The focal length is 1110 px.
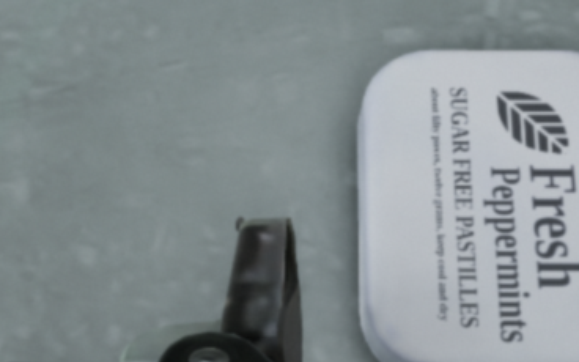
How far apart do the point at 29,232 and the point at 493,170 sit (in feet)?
0.27

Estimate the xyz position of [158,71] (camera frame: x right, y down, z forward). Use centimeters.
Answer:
(-2.5, -2.1, 21.4)

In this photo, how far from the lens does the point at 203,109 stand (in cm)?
21.1

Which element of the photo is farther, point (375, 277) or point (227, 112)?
point (227, 112)

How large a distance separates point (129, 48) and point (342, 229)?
5.5cm

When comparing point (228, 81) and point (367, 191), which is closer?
point (367, 191)

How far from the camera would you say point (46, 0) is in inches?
8.70

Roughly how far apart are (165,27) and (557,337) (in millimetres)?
96

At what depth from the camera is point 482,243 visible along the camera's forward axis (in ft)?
0.60

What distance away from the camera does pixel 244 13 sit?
0.719 feet

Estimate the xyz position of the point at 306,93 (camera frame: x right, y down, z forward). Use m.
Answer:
(0.003, -0.017, 0.212)

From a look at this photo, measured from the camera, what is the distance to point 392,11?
0.717 feet

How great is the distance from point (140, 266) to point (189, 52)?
4.4 cm

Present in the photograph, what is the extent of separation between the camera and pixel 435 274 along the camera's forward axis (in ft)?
0.59

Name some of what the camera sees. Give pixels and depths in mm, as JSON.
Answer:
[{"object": "small white case", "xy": [494, 290], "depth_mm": 180}]

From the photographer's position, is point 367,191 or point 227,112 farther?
point 227,112

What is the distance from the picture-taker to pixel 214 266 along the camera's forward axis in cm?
19.8

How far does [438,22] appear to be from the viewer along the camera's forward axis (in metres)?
0.22
